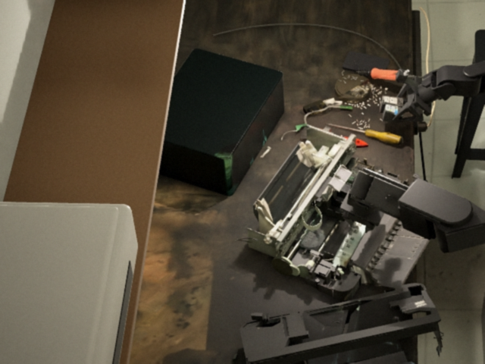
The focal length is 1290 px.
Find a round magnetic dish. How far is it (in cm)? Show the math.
Position in the image: (349, 86)
Edge pixels: (335, 83), (371, 93)
Size in the image = √((371 - 335)² + (93 - 83)²) = 37 px
True size ≈ 10.7 cm
Depth = focal length · true size / size in the image = 1290 · 10.7 / 37 = 373.1 cm
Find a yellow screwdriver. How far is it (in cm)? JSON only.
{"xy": [398, 139], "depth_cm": 349.3}
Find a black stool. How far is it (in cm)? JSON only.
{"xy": [470, 110], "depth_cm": 419.0}
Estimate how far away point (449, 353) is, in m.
3.915
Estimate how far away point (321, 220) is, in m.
3.235
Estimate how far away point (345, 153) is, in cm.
339.2
